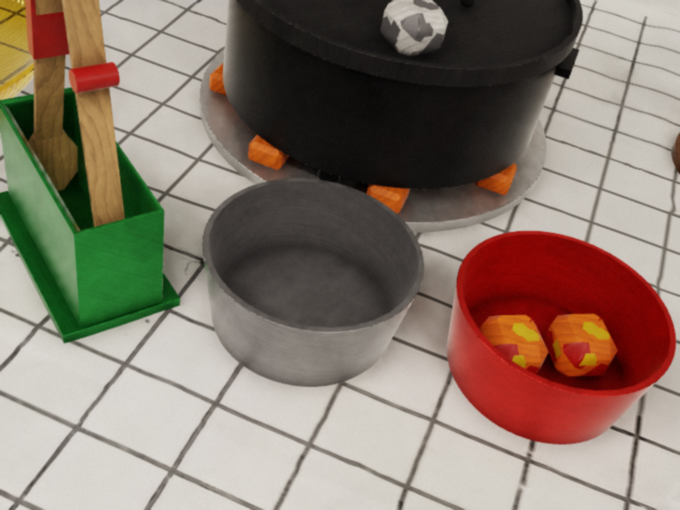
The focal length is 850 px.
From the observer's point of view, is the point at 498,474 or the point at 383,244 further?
the point at 383,244

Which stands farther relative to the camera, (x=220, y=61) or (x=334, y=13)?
(x=220, y=61)

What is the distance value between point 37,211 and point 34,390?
0.292ft

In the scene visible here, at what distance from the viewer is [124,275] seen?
0.40m

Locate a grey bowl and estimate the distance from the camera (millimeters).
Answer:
[328,271], 459 millimeters

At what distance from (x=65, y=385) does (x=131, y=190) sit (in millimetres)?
95

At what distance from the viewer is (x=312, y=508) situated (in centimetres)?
36.1

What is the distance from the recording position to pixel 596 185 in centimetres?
57.1

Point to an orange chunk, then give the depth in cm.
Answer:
(587, 336), 42.0 cm

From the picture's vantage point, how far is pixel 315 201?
1.489 ft

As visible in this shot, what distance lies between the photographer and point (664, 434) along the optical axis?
0.42 m

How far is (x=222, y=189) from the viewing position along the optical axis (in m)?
0.50

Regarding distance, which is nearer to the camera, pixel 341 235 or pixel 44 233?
pixel 44 233

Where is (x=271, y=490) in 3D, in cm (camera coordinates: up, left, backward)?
(-10.1, 3.0, -36.5)

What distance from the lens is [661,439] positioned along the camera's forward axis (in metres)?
0.42

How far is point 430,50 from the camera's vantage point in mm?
457

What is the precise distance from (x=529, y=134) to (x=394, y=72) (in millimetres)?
131

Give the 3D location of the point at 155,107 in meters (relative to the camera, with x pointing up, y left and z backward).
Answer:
(0.097, 0.121, -0.556)

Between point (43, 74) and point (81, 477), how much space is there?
188 millimetres
